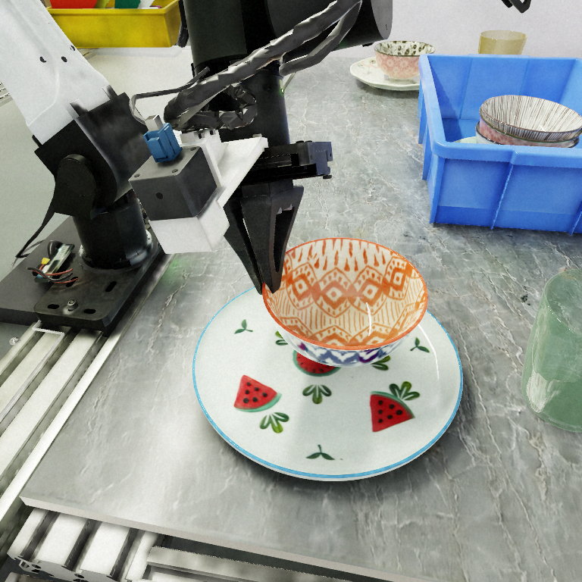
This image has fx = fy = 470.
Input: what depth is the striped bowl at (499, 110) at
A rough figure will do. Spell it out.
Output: sixty centimetres
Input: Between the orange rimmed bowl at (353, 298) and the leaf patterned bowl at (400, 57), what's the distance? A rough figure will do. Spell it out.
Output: sixty-six centimetres
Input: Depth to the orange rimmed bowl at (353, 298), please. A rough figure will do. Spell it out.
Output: thirty-nine centimetres
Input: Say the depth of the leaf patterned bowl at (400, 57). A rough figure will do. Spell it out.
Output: eighty-seven centimetres
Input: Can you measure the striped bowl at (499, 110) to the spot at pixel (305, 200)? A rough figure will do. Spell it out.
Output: twenty-seven centimetres
